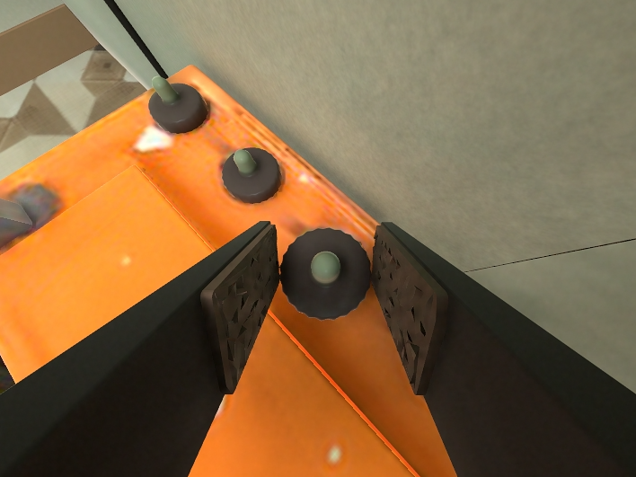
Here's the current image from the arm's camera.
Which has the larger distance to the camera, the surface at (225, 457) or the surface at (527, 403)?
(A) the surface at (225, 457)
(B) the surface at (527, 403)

(A) the surface at (225, 457)

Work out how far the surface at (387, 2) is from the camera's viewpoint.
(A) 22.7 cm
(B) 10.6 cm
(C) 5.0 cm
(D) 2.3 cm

(C) 5.0 cm

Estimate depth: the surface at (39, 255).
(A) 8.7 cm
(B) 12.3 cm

(B) 12.3 cm

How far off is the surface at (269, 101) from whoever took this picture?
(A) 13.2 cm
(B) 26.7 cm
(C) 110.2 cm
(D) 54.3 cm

(A) 13.2 cm

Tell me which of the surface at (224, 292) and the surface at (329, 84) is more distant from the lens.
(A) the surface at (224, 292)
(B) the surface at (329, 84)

(B) the surface at (329, 84)

